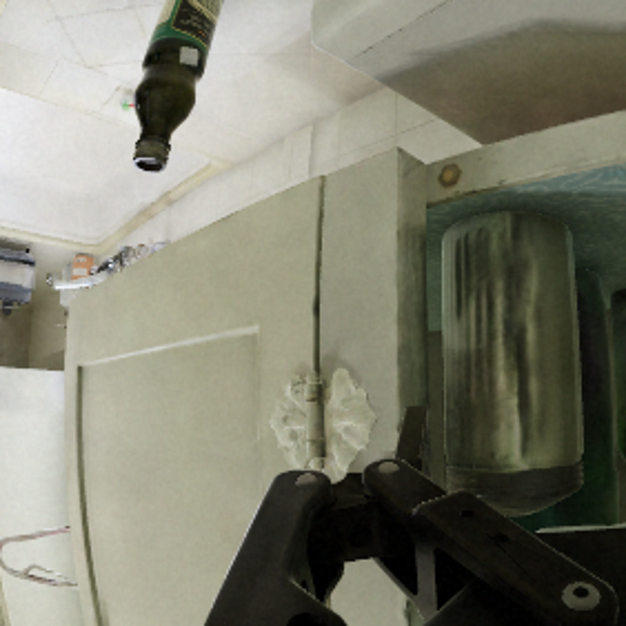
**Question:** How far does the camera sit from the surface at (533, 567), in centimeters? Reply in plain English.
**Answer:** The depth is 6.4 cm.

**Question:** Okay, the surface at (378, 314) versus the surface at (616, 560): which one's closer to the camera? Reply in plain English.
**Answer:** The nearer one is the surface at (616, 560).

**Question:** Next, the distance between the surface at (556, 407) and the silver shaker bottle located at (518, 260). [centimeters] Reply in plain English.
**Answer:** Approximately 6.8 cm.

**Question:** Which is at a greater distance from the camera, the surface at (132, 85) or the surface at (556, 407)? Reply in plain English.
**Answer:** The surface at (132, 85), it's more distant.

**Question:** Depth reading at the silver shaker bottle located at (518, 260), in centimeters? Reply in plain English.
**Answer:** It's about 21.2 cm away.

